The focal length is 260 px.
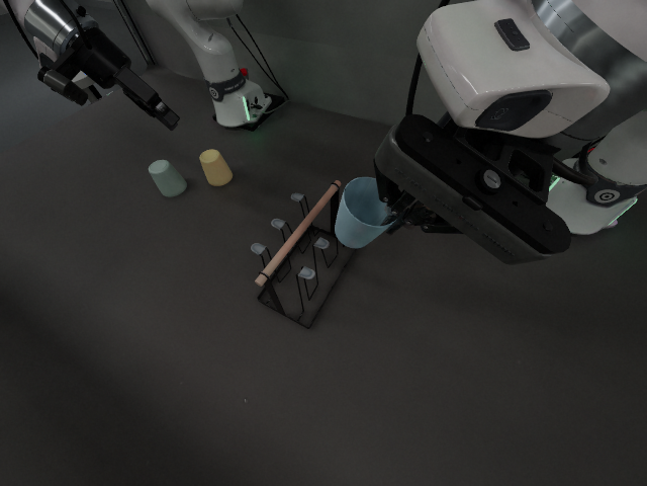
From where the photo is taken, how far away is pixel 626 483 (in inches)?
15.05

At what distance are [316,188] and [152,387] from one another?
58.4 cm

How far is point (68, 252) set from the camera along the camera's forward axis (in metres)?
0.66

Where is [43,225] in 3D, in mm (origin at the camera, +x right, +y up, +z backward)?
(-776, 49, -716)

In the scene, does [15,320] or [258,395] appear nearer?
[258,395]

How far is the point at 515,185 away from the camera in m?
0.15

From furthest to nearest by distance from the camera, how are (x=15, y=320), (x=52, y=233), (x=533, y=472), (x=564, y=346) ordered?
(x=52, y=233) → (x=15, y=320) → (x=564, y=346) → (x=533, y=472)

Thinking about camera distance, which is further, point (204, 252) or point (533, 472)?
point (204, 252)

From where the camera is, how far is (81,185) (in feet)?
2.62

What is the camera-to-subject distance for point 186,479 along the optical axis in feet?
1.34

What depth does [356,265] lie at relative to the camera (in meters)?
0.60

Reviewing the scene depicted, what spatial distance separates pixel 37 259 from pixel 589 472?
3.921 feet

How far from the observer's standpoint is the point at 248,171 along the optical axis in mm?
801

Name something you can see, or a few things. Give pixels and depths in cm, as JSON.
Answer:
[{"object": "green cup", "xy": [171, 179], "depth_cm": 72.0}, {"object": "yellow cup", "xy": [218, 170], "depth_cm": 73.5}, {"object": "black cup holder", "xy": [284, 251], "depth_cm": 42.1}]

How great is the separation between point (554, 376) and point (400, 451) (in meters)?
0.31

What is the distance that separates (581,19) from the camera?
0.11 m

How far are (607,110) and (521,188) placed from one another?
0.05 m

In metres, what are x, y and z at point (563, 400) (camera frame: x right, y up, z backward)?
(0.411, -0.269, -0.442)
